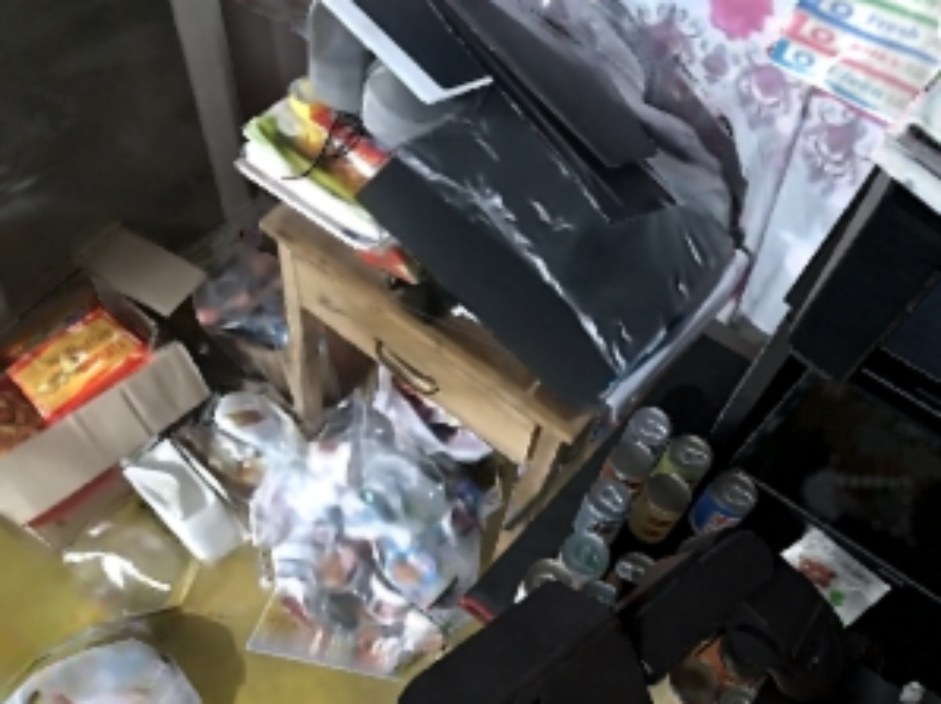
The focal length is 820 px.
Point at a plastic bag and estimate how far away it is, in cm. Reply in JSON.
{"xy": [396, 541], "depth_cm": 151.5}
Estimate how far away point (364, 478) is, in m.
1.588
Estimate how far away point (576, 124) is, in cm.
86.0
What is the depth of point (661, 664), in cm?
59.4
